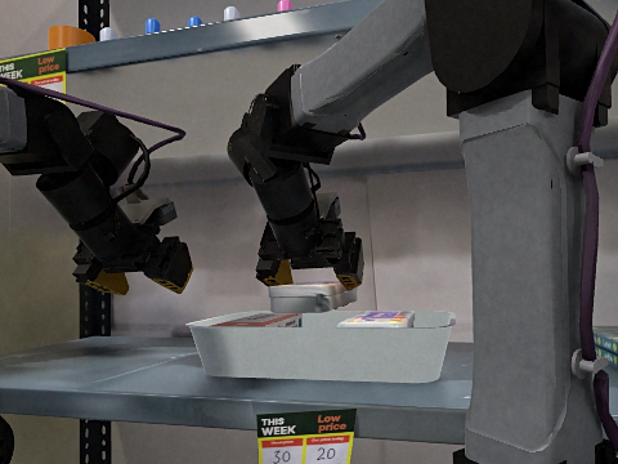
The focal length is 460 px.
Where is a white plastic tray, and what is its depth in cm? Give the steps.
Location: (386, 361)
Opposite edges: (196, 346), (446, 346)
Span in the image = 446 - 196 = 250 px
Real span ≈ 29.4 cm
Depth = focal length * real span / span in the image = 460 * 29.4 / 250 = 54.1 cm
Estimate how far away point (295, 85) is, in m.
0.42
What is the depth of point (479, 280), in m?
0.26
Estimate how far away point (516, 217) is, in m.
0.24
